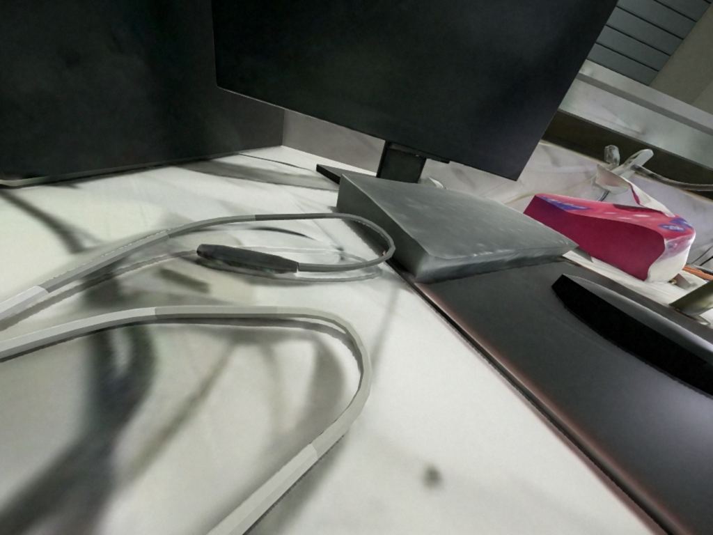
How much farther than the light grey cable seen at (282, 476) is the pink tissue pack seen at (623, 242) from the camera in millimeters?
approx. 272 mm
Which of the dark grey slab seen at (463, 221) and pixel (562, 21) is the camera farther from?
pixel (562, 21)
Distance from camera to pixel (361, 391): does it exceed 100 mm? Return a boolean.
false
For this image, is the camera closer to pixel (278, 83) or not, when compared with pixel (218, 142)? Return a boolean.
true
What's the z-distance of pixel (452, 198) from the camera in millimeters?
approx. 242 mm
